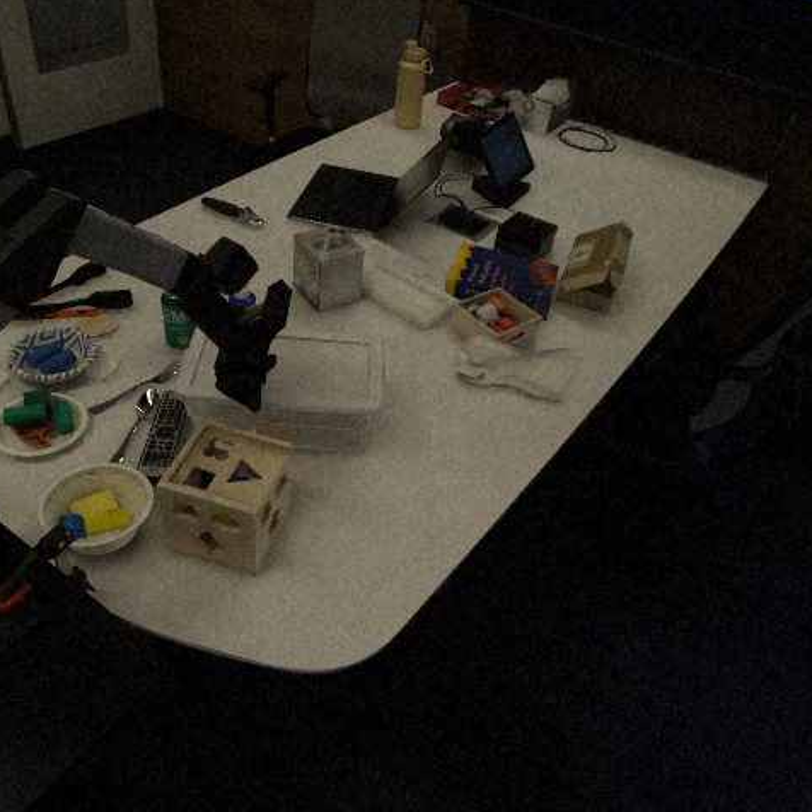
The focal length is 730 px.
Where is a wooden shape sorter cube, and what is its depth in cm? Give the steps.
Location: (265, 463)
Endpoints: (204, 561), (243, 429)
Size in pixels = √((243 - 204)² + (561 - 429)²) = 138 px
True size ≈ 19.6 cm
Depth = focal length × true size / size in pixels = 730 × 19.6 / 138 = 103.7 cm
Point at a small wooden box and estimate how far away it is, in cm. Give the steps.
Location: (522, 316)
Endpoints: (453, 309), (540, 322)
Size in pixels = √((540 - 453)² + (322 - 309)²) = 88 px
True size ≈ 18.3 cm
Depth = focal length × true size / size in pixels = 730 × 18.3 / 88 = 151.8 cm
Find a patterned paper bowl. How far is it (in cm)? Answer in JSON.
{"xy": [87, 352], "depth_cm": 133.7}
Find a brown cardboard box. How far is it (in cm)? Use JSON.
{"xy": [603, 258], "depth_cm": 166.9}
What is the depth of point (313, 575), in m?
1.057
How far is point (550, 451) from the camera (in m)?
1.313
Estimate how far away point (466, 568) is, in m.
2.017
